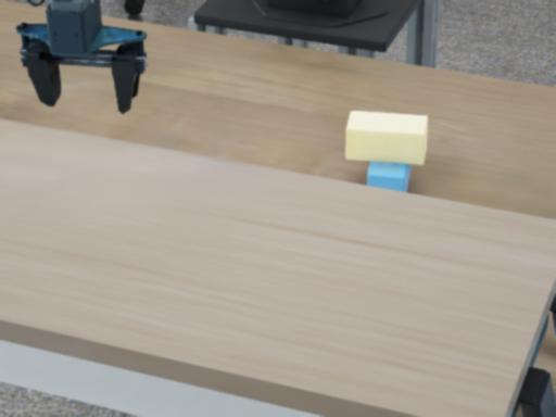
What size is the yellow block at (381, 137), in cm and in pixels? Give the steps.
True span ≈ 6.2 cm
Opposite edges: (346, 135), (426, 140)
Span in the image = sqrt((426 - 346)^2 + (140 - 135)^2) = 80 px
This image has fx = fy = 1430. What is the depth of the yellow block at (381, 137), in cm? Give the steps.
Depth = focal length * true span / span in the image = 1430 * 6.2 / 80 = 110.8 cm
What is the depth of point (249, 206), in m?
0.89
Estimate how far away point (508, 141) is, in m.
1.21
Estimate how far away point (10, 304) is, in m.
0.81
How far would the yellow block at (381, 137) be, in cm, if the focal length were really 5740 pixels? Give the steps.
Depth = focal length * true span / span in the image = 5740 * 6.2 / 80 = 444.9 cm
